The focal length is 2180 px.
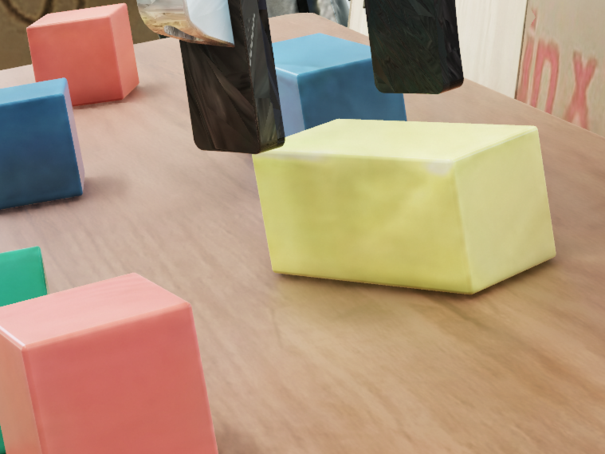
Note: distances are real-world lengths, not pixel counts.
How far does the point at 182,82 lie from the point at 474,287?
334 millimetres

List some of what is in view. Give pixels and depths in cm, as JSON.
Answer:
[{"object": "pinkish-red cube", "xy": [92, 435], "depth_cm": 35.7}, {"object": "blue cube", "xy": [35, 159], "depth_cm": 59.9}, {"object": "yellow block", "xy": [421, 183], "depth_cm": 44.6}]

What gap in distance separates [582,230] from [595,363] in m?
0.094

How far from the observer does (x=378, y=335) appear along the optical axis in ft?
1.415

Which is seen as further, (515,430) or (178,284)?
(178,284)

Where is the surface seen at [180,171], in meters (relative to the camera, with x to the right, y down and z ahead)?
(-0.034, -0.016, 0.616)

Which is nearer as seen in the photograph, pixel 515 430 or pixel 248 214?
pixel 515 430

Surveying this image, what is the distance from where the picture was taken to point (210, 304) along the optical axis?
1.554ft

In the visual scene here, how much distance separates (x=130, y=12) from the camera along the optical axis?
1664mm

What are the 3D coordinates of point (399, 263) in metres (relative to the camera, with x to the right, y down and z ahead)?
(0.020, 0.008, 0.457)

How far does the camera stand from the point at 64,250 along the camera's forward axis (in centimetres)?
54.5

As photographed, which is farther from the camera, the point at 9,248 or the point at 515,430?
the point at 9,248

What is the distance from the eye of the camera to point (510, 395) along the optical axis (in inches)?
15.10

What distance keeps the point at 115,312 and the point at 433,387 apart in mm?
66

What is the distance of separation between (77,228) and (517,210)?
0.153m

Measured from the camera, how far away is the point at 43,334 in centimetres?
35.5

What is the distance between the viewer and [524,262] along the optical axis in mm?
456

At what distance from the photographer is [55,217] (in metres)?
0.584
